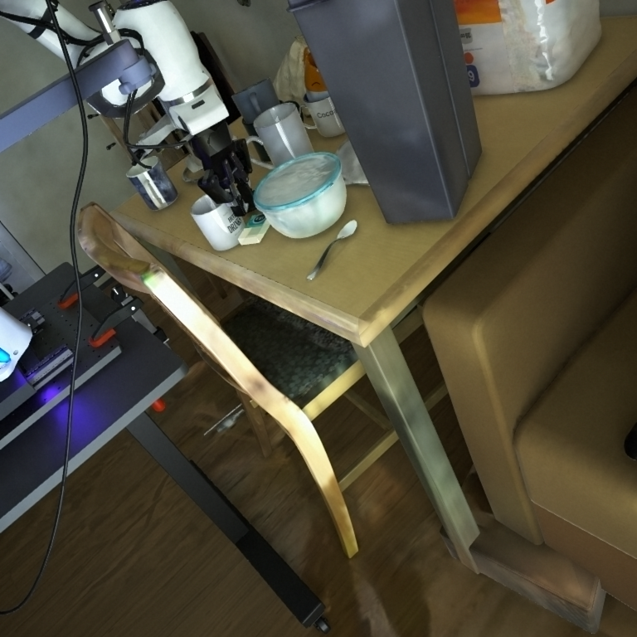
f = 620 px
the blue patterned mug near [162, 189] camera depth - 52.6 inches
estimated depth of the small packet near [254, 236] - 42.5 inches
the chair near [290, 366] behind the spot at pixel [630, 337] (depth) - 10.9 inches
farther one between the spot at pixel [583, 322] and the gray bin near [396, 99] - the spot at pixel [583, 322]
